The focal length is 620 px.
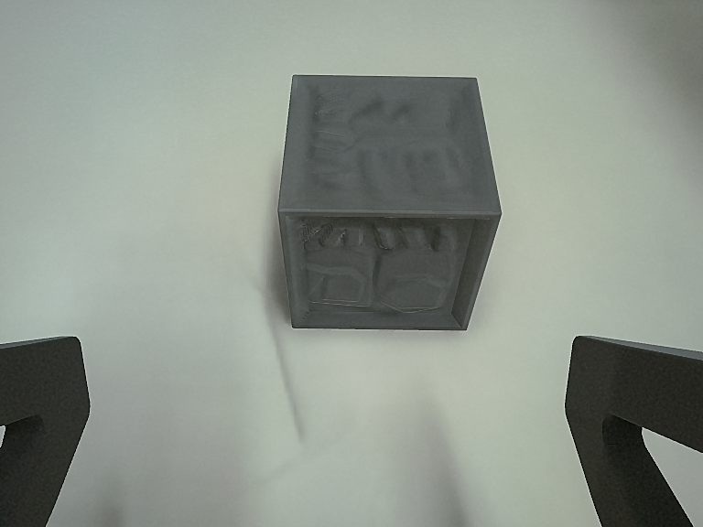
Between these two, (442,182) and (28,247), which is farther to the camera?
(28,247)

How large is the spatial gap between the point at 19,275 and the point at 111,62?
0.12 meters

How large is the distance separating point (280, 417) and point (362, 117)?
0.09 meters

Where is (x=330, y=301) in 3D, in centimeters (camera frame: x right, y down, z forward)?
(-0.6, 1.1, 18.1)

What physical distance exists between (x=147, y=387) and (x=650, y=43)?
26.1 centimetres

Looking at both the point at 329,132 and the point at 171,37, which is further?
the point at 171,37

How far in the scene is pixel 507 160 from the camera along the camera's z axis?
236 millimetres

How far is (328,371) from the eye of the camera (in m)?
0.18

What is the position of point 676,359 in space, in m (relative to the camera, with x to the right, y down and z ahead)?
(0.036, 0.011, 0.070)

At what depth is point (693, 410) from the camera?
0.219ft

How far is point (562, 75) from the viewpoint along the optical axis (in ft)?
0.88

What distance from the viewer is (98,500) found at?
0.517ft

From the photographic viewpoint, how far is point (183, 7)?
0.978 ft

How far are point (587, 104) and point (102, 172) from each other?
194 millimetres

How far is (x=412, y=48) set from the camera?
0.28m

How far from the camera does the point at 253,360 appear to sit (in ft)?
0.60

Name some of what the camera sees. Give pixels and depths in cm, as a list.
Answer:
- dark grey block (423, 188): 15.4 cm
